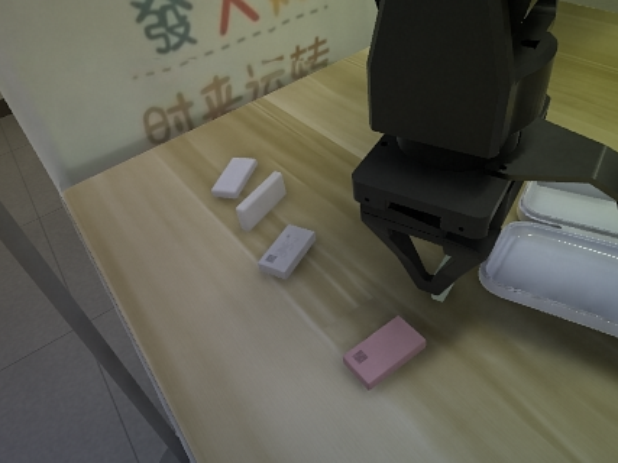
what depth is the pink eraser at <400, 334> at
about 287 millimetres
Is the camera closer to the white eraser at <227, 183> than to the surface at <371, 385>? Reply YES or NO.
NO
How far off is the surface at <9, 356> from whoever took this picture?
about 1284 millimetres
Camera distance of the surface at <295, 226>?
about 368 millimetres
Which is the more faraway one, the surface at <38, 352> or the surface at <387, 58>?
the surface at <38, 352>
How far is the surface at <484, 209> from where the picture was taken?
about 201 millimetres
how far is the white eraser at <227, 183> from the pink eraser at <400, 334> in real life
about 210 millimetres
